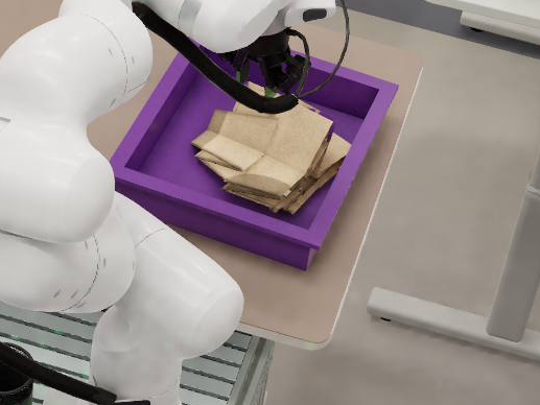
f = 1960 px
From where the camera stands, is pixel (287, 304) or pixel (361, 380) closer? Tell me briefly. Pixel (287, 304), I think.
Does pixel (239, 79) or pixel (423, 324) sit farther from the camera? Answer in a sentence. Pixel (423, 324) lies farther out.
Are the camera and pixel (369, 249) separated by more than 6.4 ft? Yep
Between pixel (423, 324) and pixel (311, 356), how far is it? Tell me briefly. Around 0.7 ft.
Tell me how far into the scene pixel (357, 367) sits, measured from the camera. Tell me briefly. Maybe 11.8 ft.
